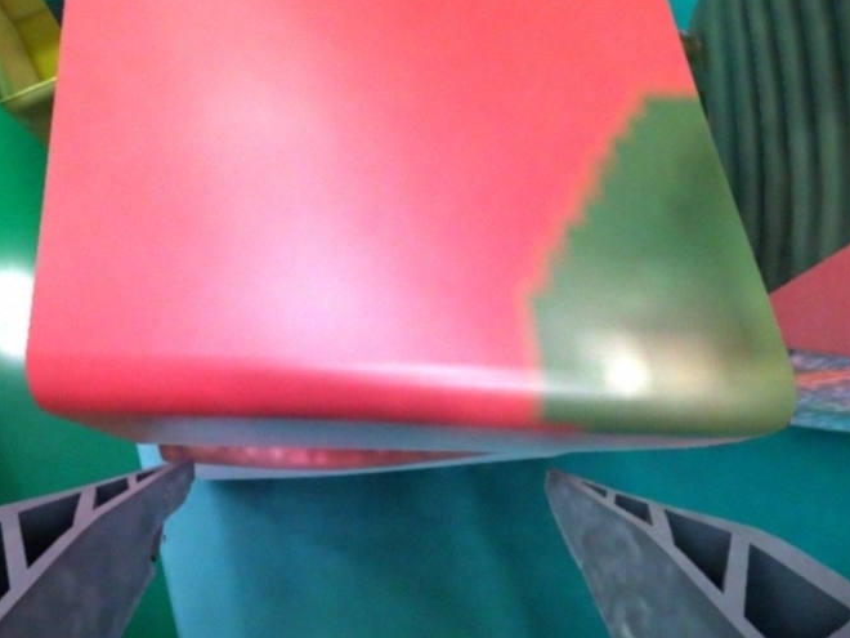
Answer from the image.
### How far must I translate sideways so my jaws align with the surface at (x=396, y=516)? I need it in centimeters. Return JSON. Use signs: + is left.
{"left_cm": -1.0}

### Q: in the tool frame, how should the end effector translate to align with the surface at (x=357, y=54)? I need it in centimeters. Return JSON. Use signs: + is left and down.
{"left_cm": 0.3, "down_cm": -8.0}

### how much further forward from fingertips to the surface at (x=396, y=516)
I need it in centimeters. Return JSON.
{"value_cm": 9.3}

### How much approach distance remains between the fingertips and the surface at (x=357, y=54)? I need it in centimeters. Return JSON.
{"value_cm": 1.8}

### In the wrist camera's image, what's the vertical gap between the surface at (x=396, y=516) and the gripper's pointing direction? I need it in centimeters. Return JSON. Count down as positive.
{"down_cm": 6.5}

